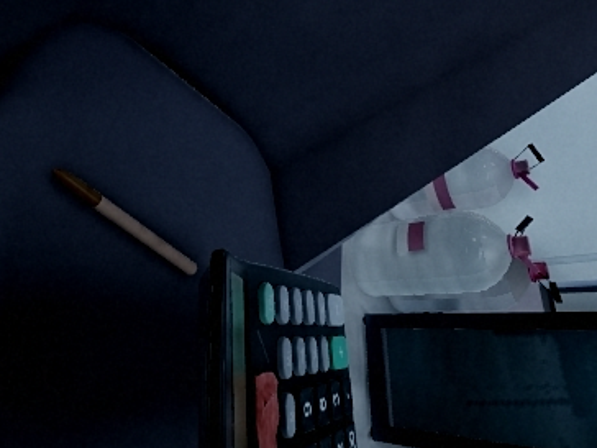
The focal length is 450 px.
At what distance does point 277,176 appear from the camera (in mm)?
440

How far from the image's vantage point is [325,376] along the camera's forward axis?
240 millimetres

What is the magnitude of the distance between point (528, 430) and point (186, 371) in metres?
1.298

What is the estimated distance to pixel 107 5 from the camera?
273 mm

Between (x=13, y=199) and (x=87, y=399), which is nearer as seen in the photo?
(x=13, y=199)

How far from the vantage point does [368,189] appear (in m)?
0.398

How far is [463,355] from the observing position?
4.804 ft

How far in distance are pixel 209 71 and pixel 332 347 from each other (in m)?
0.246

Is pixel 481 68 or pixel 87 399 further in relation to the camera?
pixel 481 68

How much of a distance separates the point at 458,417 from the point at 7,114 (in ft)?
4.868

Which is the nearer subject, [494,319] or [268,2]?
[268,2]

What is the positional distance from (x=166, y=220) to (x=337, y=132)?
0.174 metres

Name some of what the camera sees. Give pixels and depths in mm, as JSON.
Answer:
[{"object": "water bottle", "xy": [446, 238], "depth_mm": 1468}, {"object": "pen", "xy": [117, 214], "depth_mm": 272}]

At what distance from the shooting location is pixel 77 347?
0.817 feet

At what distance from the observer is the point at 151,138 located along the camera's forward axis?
317 millimetres

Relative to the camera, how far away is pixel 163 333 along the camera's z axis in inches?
11.97

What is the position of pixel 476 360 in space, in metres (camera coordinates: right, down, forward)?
(0.494, 0.382, 1.444)

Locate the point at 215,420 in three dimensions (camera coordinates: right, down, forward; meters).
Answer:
(-0.025, 0.056, 0.133)
